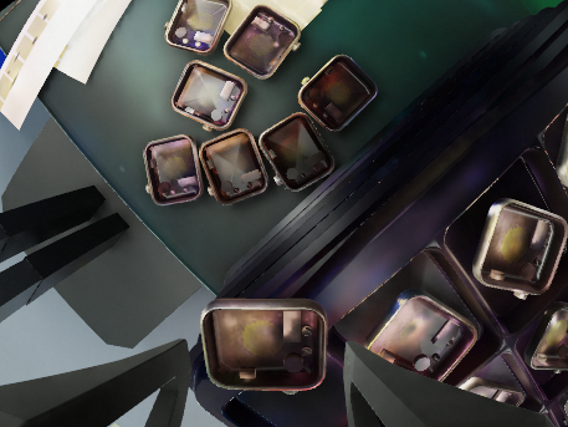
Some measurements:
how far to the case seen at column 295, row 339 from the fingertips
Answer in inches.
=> 0.6 inches
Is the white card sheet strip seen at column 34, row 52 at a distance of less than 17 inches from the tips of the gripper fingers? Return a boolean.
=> true
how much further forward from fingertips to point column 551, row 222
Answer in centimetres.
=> 2.9 centimetres
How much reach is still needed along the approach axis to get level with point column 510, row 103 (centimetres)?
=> 2.5 centimetres
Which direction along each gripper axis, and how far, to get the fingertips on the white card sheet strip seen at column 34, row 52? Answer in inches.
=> 7.7 inches to the left; 6.1 inches up; 5.2 inches forward
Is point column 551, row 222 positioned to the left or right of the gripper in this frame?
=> right
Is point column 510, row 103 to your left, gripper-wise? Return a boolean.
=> false
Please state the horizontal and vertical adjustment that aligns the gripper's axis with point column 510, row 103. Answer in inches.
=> 3.7 inches to the right; 3.5 inches up
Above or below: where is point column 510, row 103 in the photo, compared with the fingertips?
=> above
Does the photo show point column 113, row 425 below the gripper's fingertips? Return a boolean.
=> true
